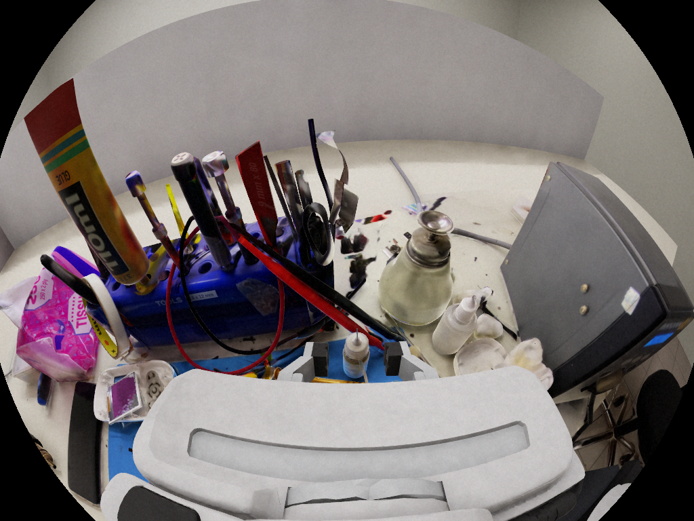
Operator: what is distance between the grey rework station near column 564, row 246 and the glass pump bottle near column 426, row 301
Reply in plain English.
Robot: The grey rework station near column 564, row 246 and the glass pump bottle near column 426, row 301 are 15.1 cm apart.
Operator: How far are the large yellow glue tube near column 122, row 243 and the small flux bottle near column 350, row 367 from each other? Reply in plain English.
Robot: The small flux bottle near column 350, row 367 lies at a distance from the large yellow glue tube near column 122, row 243 of about 19.8 cm.
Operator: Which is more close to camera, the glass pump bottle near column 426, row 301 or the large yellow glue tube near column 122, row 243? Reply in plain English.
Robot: When the glass pump bottle near column 426, row 301 and the large yellow glue tube near column 122, row 243 are compared by distance to the camera, the closer is the large yellow glue tube.
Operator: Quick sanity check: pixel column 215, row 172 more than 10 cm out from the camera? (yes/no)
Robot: yes
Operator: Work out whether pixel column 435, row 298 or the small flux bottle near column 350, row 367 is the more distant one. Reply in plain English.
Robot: Between the small flux bottle near column 350, row 367 and pixel column 435, row 298, the one that lies farther from the camera is pixel column 435, row 298.
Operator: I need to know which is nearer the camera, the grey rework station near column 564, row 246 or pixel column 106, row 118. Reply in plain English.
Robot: Of pixel column 106, row 118 and the grey rework station near column 564, row 246, the one nearer the lens is the grey rework station near column 564, row 246.
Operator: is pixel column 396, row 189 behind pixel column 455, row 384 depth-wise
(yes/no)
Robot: yes
